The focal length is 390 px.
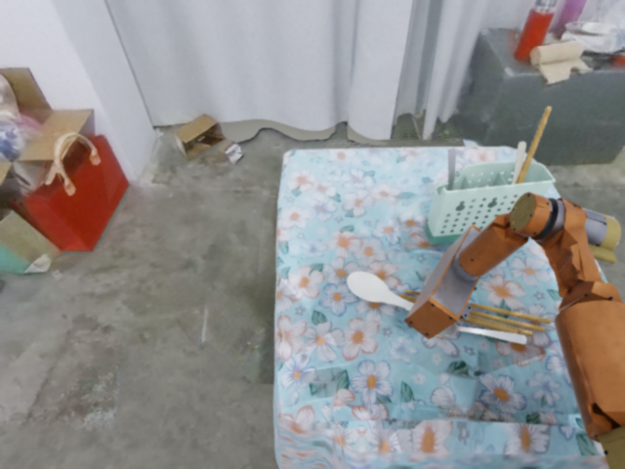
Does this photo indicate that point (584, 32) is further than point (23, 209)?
Yes

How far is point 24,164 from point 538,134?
1401 millimetres

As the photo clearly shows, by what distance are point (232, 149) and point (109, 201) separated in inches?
21.35

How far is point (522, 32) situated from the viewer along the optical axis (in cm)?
138.5

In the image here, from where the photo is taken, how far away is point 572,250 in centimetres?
37.9

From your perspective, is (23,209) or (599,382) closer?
(599,382)

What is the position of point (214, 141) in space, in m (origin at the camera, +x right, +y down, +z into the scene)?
(-0.451, -0.429, 1.812)

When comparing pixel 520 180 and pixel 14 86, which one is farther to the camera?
pixel 14 86

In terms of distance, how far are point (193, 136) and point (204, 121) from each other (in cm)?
10.2

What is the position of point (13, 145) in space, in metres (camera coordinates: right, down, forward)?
(-0.953, -0.285, 1.254)

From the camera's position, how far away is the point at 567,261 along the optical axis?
0.382 meters

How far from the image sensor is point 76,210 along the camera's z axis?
1.359 meters

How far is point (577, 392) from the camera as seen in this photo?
0.986 feet

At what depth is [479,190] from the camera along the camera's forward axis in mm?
677

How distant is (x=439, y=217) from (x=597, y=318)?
42.3cm

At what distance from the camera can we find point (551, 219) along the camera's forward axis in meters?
0.412

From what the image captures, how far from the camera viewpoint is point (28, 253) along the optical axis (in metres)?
1.335

